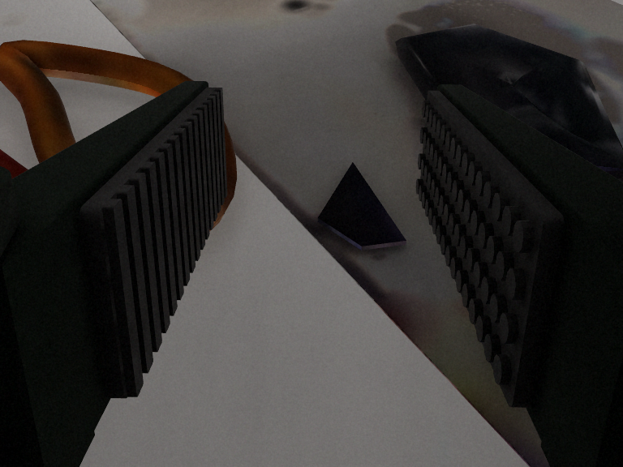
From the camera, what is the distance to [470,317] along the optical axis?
3.01 inches

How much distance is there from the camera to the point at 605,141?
0.171 metres

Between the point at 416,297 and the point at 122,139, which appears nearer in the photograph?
the point at 122,139

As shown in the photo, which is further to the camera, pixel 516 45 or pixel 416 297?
pixel 516 45

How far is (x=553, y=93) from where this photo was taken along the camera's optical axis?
0.182 m

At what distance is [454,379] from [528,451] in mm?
19

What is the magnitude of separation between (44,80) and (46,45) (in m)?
0.020

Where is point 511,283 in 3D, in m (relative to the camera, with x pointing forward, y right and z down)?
(0.061, 0.020, 0.005)

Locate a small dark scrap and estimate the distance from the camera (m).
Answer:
(354, 203), 0.160 m

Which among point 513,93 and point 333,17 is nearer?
point 513,93

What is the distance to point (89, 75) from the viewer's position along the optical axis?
196mm

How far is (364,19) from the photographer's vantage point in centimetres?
23.8

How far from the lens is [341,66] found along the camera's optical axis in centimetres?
21.3

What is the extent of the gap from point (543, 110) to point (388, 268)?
2.95 inches

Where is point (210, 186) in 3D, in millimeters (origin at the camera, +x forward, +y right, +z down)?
(106, -18, -8)

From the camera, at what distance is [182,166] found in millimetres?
85

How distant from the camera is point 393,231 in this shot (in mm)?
153

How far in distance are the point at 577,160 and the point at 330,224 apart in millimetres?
90
